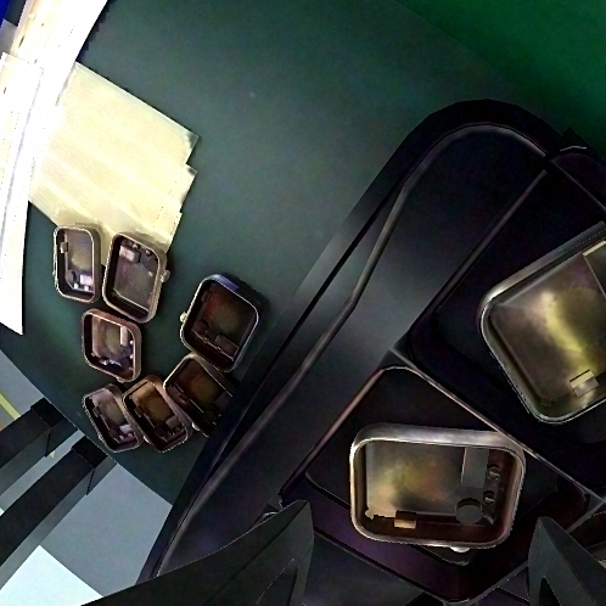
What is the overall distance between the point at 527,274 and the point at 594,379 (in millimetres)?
32

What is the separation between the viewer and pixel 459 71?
177 millimetres

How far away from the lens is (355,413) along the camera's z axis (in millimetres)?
117

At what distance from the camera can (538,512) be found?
10.7cm

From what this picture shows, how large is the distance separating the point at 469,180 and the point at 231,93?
0.168 meters

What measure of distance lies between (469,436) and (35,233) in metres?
0.296

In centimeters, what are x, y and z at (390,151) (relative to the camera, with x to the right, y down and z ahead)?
(3.7, -6.9, 19.6)

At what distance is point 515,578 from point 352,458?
76mm

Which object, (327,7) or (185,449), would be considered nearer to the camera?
(327,7)

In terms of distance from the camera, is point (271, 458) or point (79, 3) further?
point (79, 3)

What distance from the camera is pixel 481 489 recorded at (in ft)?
0.366

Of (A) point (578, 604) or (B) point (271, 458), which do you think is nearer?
(A) point (578, 604)

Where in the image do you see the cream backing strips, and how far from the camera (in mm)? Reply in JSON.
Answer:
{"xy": [113, 147], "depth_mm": 238}

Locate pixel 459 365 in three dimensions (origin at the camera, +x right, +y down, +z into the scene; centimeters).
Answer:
(3.7, 1.5, 10.2)

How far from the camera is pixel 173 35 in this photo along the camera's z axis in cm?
21.3

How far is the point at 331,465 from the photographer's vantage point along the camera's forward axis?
12.5cm

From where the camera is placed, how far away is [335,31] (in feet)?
0.619

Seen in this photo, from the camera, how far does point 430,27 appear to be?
0.575 ft
